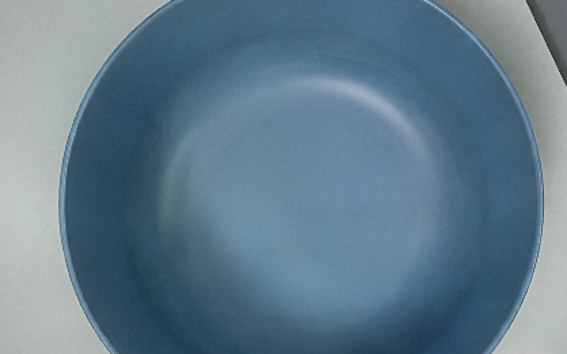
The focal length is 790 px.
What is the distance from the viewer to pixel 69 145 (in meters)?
0.185

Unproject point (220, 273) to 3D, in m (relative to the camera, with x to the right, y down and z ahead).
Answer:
(-0.018, 0.028, 0.234)

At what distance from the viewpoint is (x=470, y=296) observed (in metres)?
0.213

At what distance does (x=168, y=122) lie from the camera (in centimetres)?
23.3

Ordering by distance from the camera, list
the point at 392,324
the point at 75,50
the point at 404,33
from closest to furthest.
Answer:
the point at 404,33 < the point at 392,324 < the point at 75,50

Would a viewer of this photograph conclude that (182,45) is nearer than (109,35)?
Yes

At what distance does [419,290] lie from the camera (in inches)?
9.02

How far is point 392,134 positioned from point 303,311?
0.059 m

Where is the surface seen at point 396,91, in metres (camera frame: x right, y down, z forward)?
(0.034, -0.025, 0.234)

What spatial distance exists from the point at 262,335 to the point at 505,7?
0.413 ft

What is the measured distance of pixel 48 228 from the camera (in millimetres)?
242

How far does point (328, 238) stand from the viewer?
234 mm

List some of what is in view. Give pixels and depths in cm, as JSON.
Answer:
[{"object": "blue bowl", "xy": [342, 168], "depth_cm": 23.6}]

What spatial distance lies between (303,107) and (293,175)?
0.021 meters

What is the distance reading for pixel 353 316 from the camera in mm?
230

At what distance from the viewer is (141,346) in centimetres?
19.4

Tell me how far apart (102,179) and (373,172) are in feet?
0.260

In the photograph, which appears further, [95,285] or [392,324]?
[392,324]
